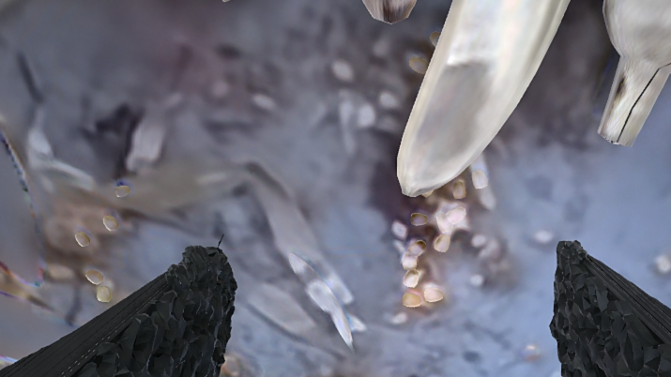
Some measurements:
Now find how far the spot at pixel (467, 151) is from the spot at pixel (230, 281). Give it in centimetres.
12.7 centimetres
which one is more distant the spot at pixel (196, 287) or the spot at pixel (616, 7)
Farther: the spot at pixel (616, 7)
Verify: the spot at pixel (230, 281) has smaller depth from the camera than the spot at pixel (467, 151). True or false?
True
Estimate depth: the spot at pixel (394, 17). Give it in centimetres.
Maybe 19.7 centimetres.
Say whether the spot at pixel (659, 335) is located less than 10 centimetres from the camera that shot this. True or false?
True
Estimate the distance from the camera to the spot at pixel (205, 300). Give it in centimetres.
About 9.5 centimetres.
